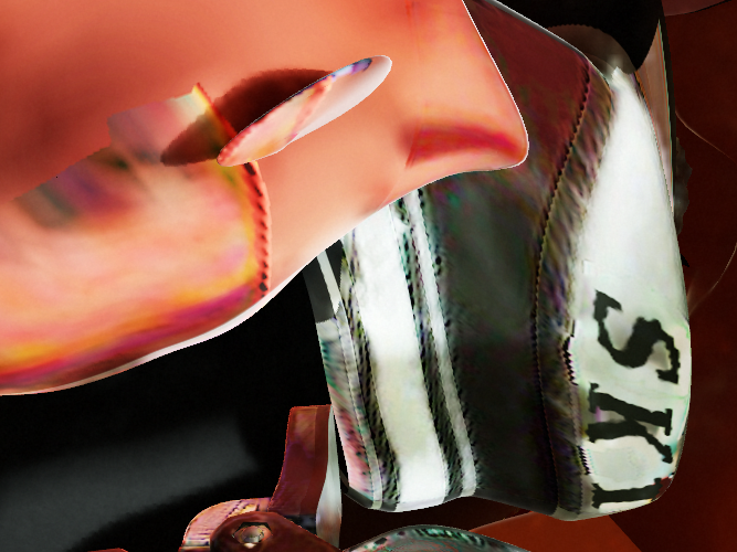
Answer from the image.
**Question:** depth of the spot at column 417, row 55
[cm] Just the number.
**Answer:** 19.4

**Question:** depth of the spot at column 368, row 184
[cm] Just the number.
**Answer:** 19.5

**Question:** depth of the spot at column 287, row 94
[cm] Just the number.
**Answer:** 18.1

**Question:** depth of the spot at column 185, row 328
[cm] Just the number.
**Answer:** 20.5

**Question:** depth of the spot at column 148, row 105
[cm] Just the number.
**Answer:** 17.1

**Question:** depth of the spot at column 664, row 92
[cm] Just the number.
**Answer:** 21.2

